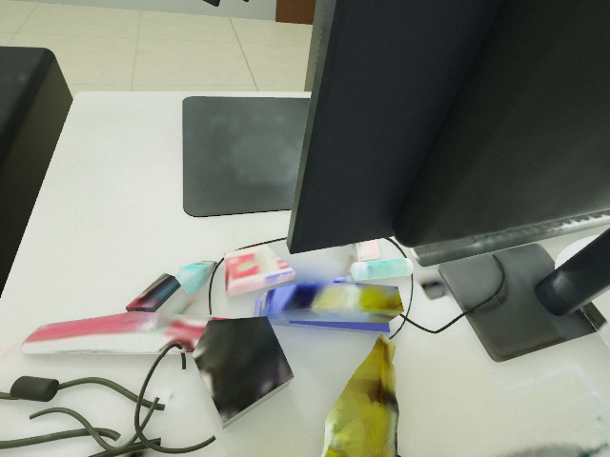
> In this photo, does the blue yellow block at 341,313 lie less than 60 centimetres from the point the shot was taken from? True or false?
true
> closer to camera: the red white packet at 238,263 or the yellow tapered block at 363,404?
the yellow tapered block
> distance camera the small teal block at 198,279
31.1 centimetres
> What's the depth to the dark cylinder at 42,394?
23.7 centimetres
> So is the surface at 359,297 further from the camera than 43 centimetres, would you say? True or false?
false
> How far off is the black block at 259,370 from whoever took this picture?
25.3 centimetres
> What's the straight distance from the yellow tapered block at 363,404 over to the red white packet at 238,263?
17.7 centimetres
> Range to the surface at 260,287?
33.4 centimetres
